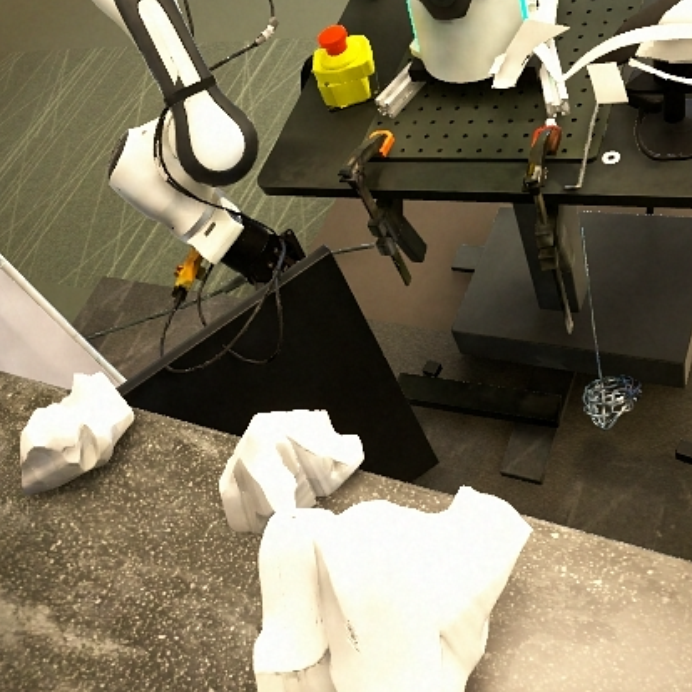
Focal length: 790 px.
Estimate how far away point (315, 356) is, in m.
1.176
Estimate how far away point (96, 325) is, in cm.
219.9
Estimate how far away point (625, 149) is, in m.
0.894
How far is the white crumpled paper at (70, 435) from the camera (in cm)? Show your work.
Actual size ≈ 12.0 cm
Opposite edges: (21, 481), (118, 392)
Size in the image = √((118 − 21)² + (481 − 392)²) = 132 px
Depth = focal length × actual size / size in the image = 790 × 12.0 / 132 = 71.8 cm
